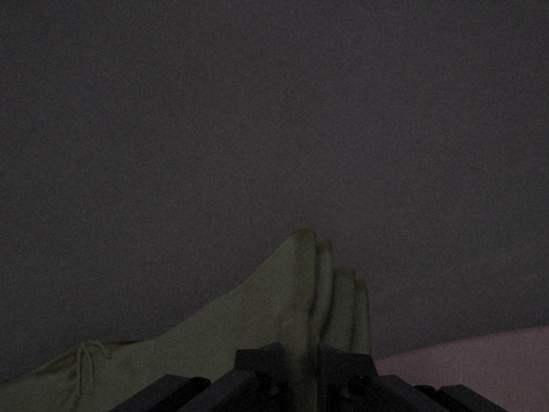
How far away from the viewer does pixel (74, 400) sit? Round it. -> 12 inches
Please tell me whether pixel (529, 402) or pixel (370, 384) is farther from the camera. -> pixel (529, 402)
Which of pixel (357, 368) or pixel (282, 263) is the shorter distance from the camera? -> pixel (357, 368)
Tell me how far into the scene pixel (32, 408) sits, measured from the camera. Round it. -> 13 inches
Using depth, how far is pixel (74, 400) from pixel (282, 263)? Round it. -> 5 inches
how far away is pixel (172, 337) from the camera in this shot
Round it. -> 12 inches
